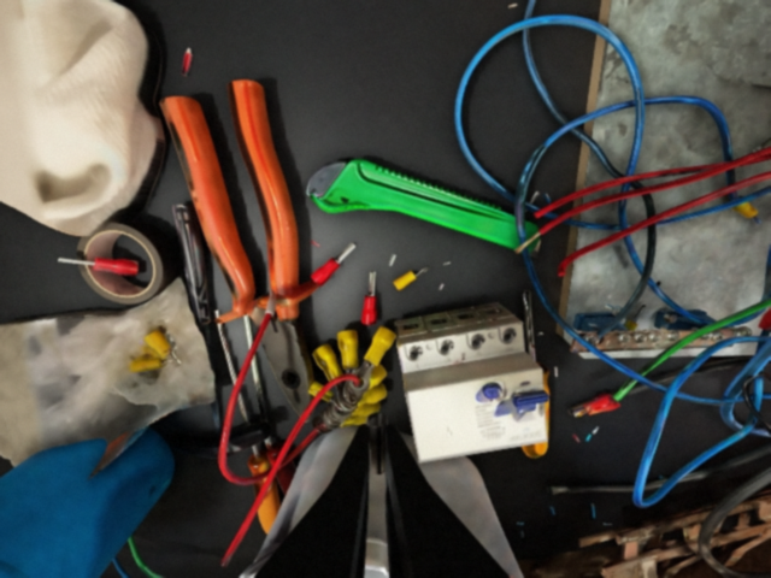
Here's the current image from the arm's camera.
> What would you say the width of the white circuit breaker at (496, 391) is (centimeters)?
7.4 cm
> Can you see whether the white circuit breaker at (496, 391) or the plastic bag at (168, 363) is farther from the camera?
the plastic bag
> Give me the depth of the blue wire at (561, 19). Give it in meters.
0.157 m
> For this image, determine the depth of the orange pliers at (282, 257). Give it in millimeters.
191 mm
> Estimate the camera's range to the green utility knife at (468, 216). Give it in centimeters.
19.4 cm
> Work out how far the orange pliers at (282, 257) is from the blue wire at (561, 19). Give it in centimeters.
20.0 cm
